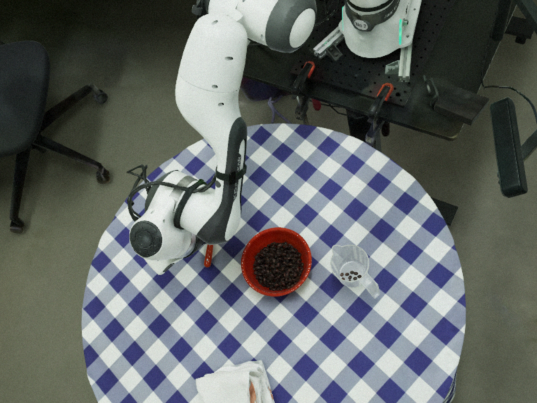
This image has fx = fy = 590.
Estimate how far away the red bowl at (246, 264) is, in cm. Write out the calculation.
Real size ≈ 16.3 cm
Edge pixels: (241, 262), (311, 262)
Apparent size = 311 − 241 = 70 px
Depth = focal length × real size ÷ apparent size = 590 × 16.3 ÷ 70 = 137.4 cm
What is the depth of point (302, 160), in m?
1.500
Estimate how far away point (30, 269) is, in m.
2.442
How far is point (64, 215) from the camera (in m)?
2.503
